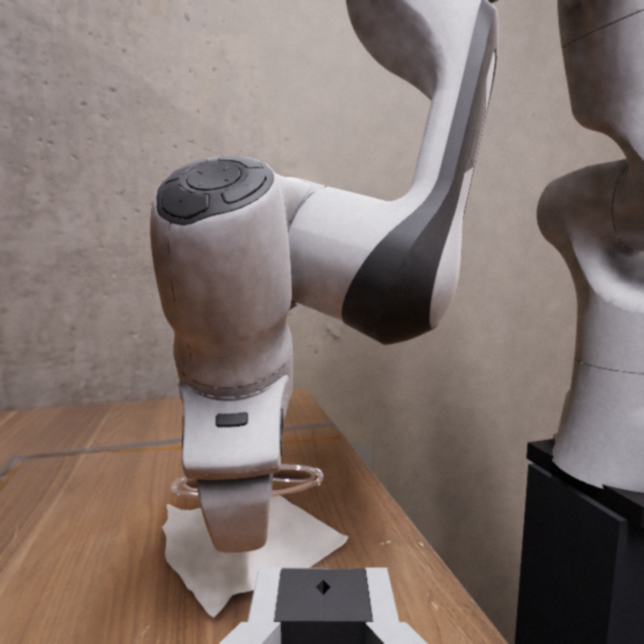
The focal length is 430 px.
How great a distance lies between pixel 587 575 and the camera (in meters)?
0.527

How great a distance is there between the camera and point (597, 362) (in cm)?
52.0

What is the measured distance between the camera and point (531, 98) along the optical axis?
40.24 inches

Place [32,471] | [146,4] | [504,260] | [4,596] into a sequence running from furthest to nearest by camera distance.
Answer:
[504,260] > [146,4] > [32,471] > [4,596]

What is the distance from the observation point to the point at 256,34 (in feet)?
2.780

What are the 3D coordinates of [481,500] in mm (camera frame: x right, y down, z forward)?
(416, 466, 1133)

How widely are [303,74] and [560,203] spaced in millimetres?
589

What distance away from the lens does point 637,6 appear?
0.409 m

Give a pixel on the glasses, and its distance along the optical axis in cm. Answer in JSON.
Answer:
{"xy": [287, 472], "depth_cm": 44.5}

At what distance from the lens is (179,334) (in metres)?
0.281

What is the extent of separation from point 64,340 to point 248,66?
63.7 centimetres

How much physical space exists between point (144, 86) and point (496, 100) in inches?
29.90

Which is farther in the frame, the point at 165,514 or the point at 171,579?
the point at 165,514

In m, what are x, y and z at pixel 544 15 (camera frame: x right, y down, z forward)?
(0.515, -0.707, 1.003)

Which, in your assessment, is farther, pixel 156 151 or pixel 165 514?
pixel 156 151

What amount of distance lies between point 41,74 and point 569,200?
0.878 meters

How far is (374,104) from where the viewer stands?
0.926 m

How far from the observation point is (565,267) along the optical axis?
110.8cm
